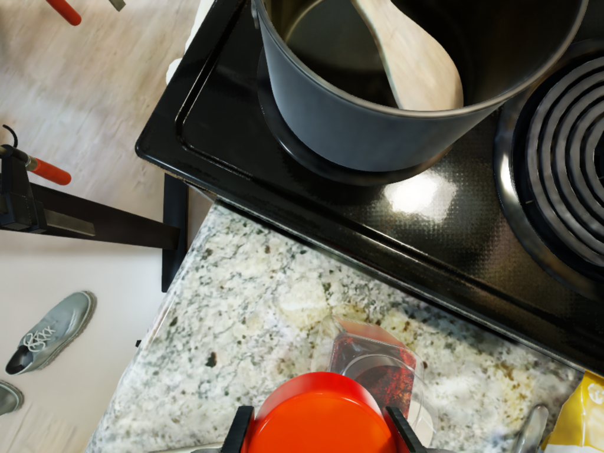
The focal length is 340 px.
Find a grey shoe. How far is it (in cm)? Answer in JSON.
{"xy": [36, 350], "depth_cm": 104.9}
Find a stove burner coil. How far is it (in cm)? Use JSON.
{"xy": [590, 243], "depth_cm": 26.9}
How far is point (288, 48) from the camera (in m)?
0.167
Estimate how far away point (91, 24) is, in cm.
128.3
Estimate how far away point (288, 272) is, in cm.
33.2
